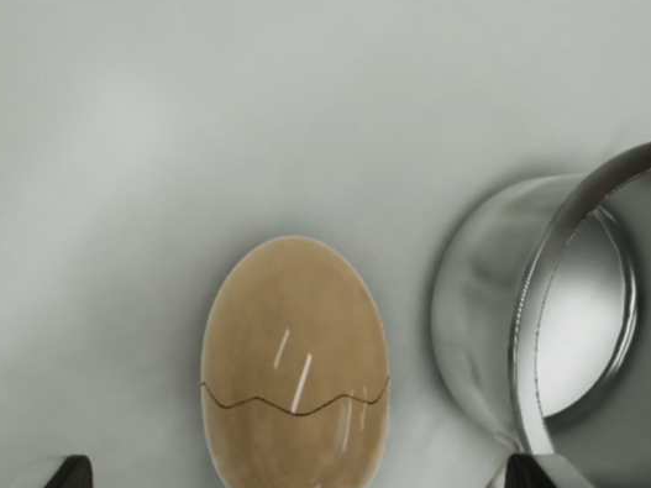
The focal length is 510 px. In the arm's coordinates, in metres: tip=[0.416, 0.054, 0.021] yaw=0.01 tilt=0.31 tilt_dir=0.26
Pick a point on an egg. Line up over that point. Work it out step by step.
Egg: at (318, 303)
Spot straight below the gripper: (259, 425)
Offset right in the picture ≈ 0.013 m
Offset up in the picture ≈ 0.023 m
Picture right, in the arm's axes = (cos(yaw), sin(yaw)) = (cos(0.01), sin(0.01)) = (1.000, 0.010)
Picture up, in the arm's axes = (-sin(yaw), cos(yaw)) = (-0.010, 1.000)
Move = offset right · picture right + offset up · picture up = 0.013 · (1.000, 0.010) + 0.023 · (-0.010, 1.000) = (0.013, 0.023) m
Target = tip + move = (0.416, 0.054) + (0.013, 0.023) = (0.429, 0.077) m
Length of the move = √(0.013² + 0.023²) = 0.026 m
Already lined up (within 0.02 m)? 0.026 ≥ 0.02, so no
